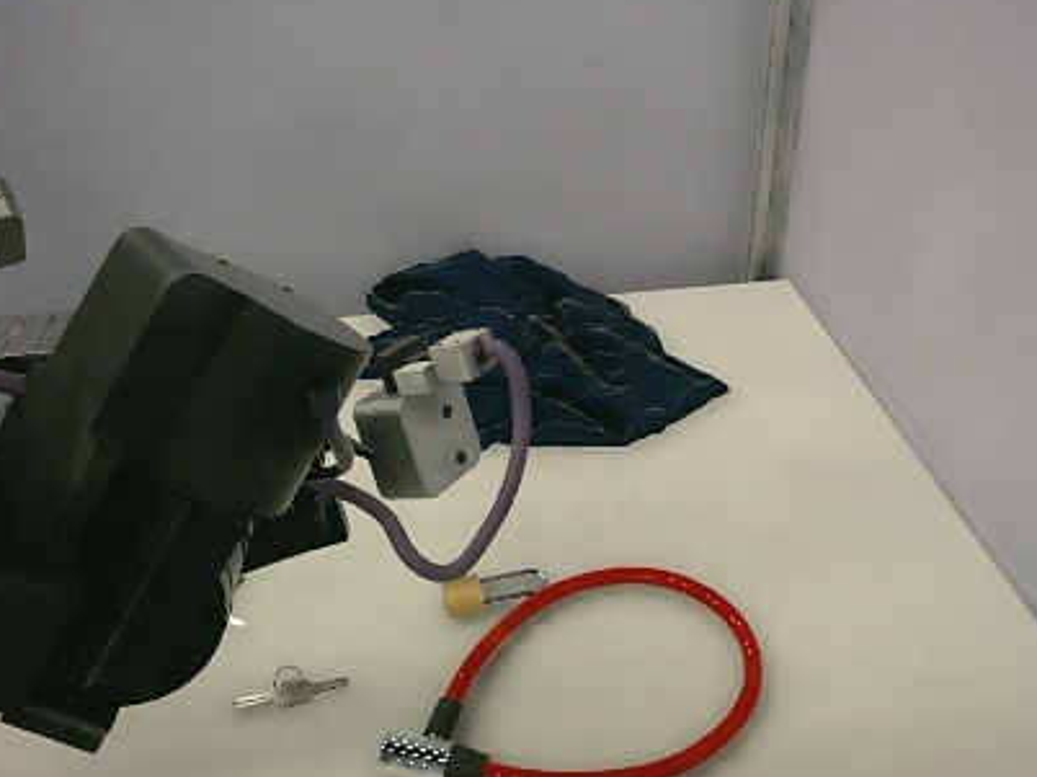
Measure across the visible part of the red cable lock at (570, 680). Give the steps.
True size ≈ 19.5 cm
Endpoints: (452, 680), (762, 680)
Apparent size = 762 - 452 = 310 px
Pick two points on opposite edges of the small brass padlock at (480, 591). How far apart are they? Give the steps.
True size ≈ 7.5 cm
Endpoints: (443, 601), (546, 575)
Apparent size = √((546 - 443)² + (601 - 575)²) = 106 px
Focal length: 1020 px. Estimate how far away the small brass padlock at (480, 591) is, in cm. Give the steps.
Depth = focal length × true size / apparent size = 1020 × 7.5 / 106 = 72.2 cm
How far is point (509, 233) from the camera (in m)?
1.078
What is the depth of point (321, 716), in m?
0.632
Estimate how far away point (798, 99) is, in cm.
103.4
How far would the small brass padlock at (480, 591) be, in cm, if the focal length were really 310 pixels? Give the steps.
Depth = focal length × true size / apparent size = 310 × 7.5 / 106 = 21.9 cm
